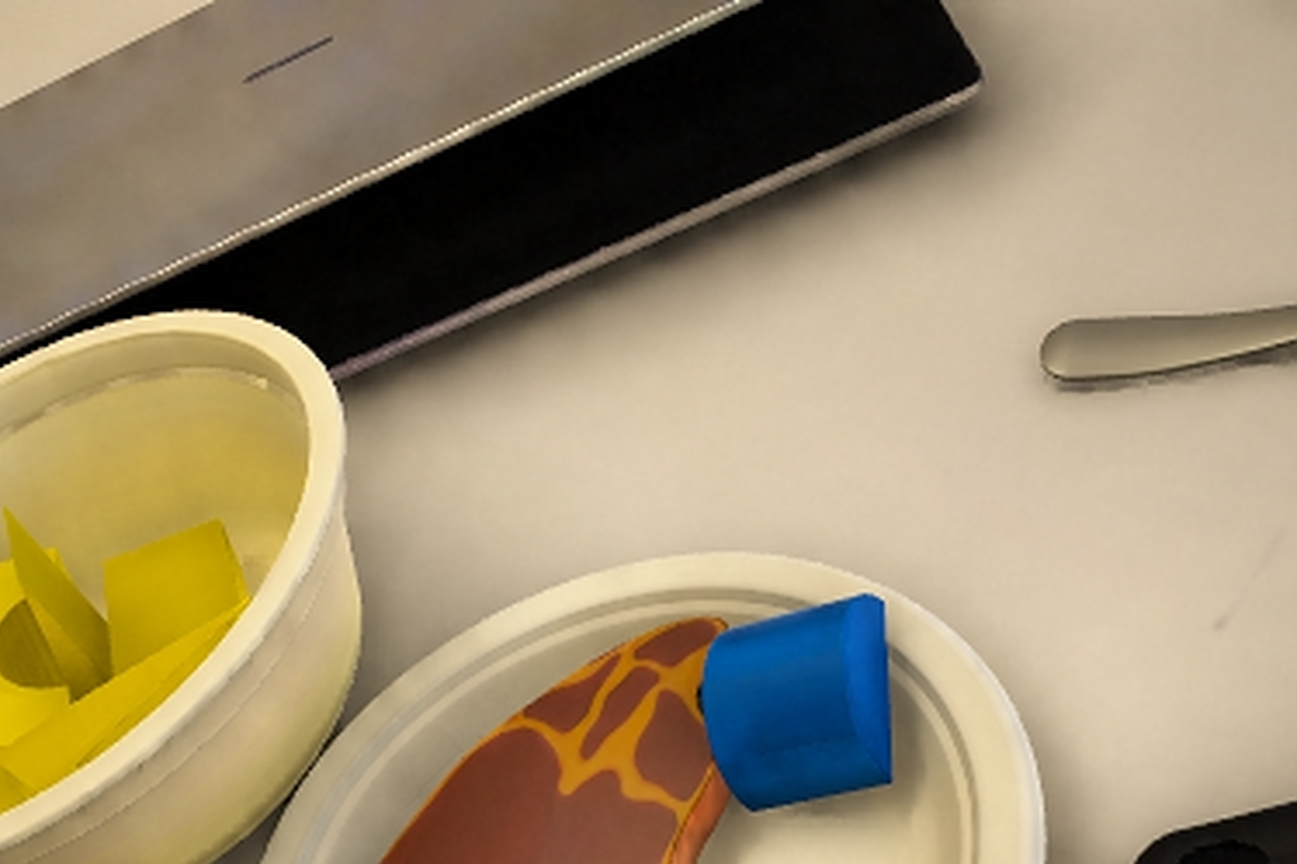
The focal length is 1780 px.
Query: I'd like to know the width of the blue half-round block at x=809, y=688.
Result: Roughly 33 millimetres
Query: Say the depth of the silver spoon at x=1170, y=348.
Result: Roughly 360 millimetres
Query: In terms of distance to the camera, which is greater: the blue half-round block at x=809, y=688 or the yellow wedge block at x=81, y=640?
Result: The yellow wedge block
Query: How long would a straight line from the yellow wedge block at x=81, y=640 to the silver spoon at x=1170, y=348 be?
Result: Roughly 236 millimetres
